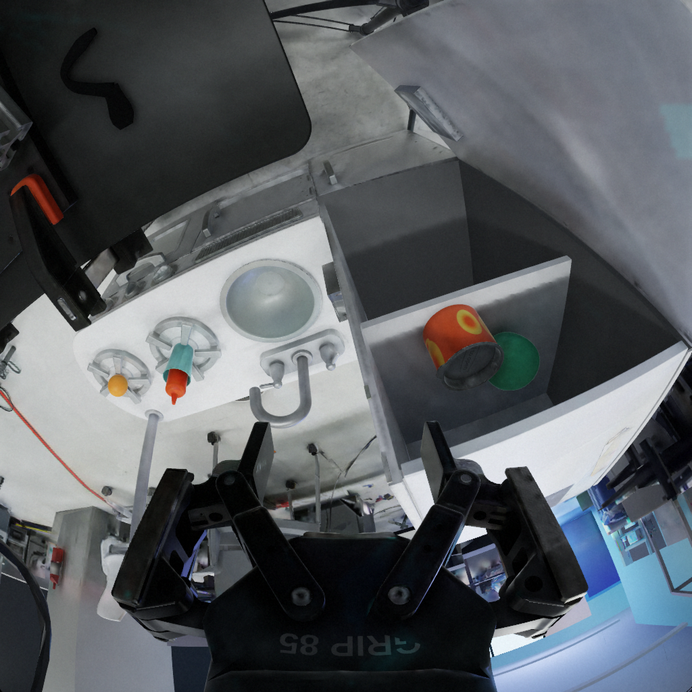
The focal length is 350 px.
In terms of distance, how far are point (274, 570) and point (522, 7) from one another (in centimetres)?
22.8

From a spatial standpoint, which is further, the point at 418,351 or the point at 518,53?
the point at 418,351

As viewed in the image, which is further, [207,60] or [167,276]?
[167,276]

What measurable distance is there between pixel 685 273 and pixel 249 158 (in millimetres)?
264

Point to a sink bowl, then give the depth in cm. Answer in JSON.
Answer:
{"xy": [283, 288], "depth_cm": 60.6}

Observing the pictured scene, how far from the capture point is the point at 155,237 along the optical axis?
0.739 metres

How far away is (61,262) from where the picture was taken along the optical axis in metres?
0.161

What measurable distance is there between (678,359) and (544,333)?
0.673 feet

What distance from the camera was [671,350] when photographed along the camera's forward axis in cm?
17.4

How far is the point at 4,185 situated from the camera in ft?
0.417

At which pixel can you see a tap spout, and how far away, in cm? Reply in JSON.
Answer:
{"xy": [263, 415], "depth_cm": 50.7}

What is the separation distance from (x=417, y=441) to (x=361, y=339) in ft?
0.906

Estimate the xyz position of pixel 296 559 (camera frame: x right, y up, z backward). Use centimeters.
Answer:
(-1.4, -6.1, -8.4)

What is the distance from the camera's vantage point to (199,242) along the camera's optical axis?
0.569m

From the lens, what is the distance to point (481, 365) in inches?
12.78

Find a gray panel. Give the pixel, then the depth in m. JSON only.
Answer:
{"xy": [402, 144], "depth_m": 0.624}

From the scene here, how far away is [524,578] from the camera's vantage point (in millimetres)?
75

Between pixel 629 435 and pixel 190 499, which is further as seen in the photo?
pixel 629 435

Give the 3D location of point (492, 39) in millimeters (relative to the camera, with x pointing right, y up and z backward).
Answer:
(81, 168, -124)

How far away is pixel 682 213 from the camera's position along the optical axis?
0.099 m

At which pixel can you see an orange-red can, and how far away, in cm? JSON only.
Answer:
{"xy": [468, 330], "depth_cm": 29.7}
